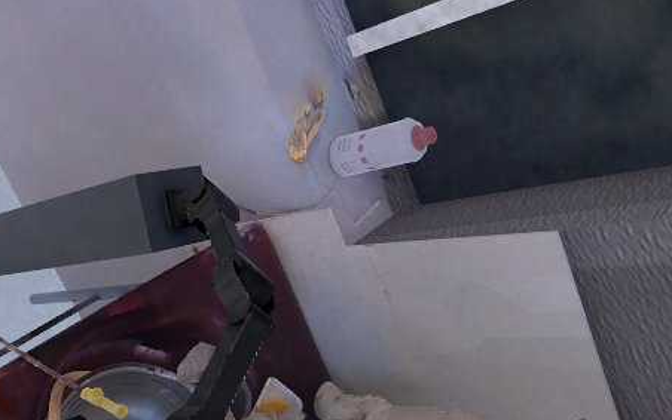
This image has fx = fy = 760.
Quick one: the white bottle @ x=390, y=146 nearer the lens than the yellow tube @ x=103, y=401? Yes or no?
no
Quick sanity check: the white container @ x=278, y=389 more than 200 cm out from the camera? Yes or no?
no
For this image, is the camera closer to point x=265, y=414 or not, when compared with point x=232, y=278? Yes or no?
no
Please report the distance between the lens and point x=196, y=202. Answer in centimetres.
126 cm
